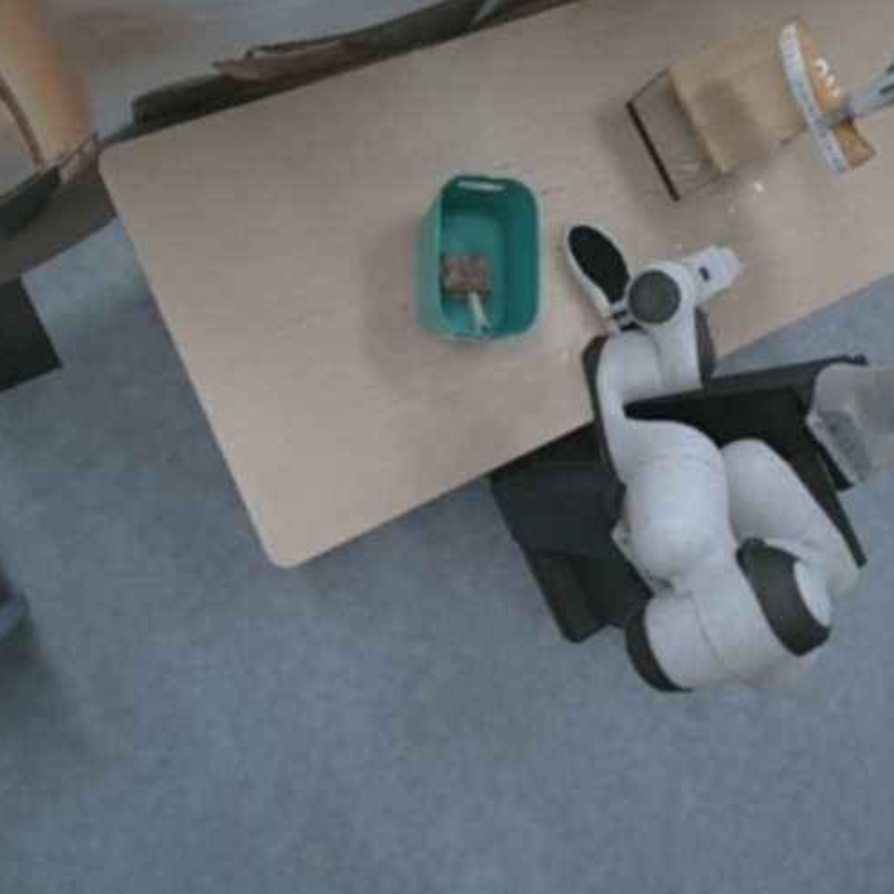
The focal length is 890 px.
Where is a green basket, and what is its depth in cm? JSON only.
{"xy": [501, 242], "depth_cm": 151.9}
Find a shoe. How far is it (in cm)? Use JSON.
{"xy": [842, 141], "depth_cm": 135.2}
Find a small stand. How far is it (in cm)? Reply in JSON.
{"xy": [721, 83], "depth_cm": 149.9}
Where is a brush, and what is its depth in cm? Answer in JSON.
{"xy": [465, 271], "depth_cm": 145.8}
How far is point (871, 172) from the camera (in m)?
1.775
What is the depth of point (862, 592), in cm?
252.3
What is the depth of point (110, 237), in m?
2.054
